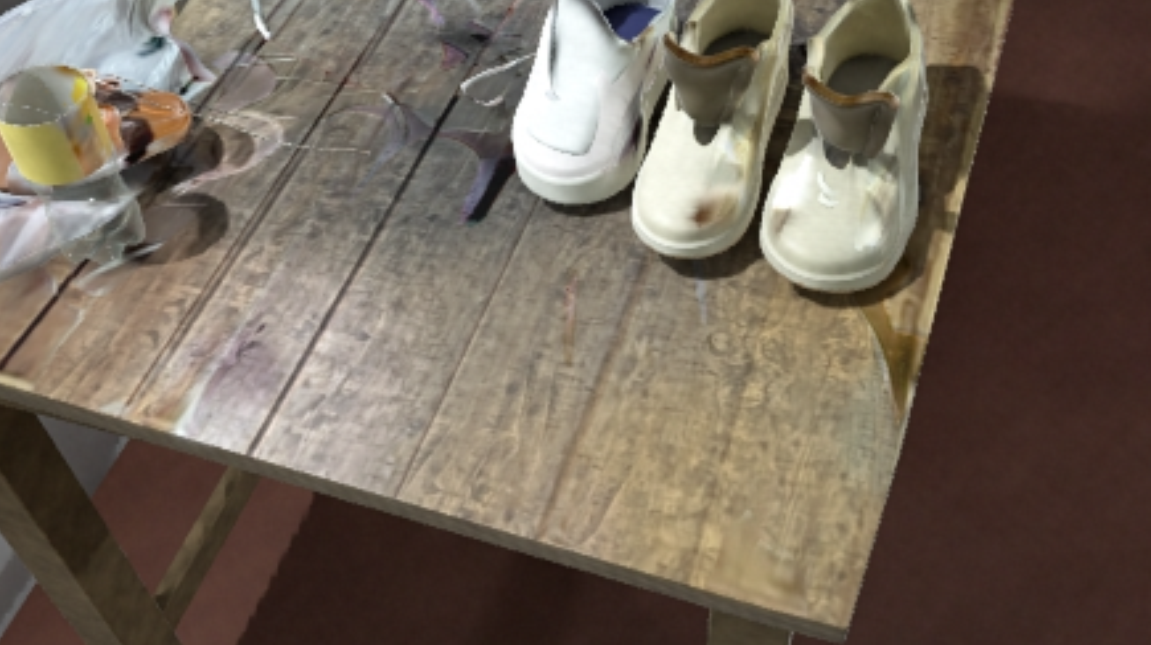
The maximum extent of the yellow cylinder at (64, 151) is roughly 6 inches.
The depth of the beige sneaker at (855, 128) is 36 inches.
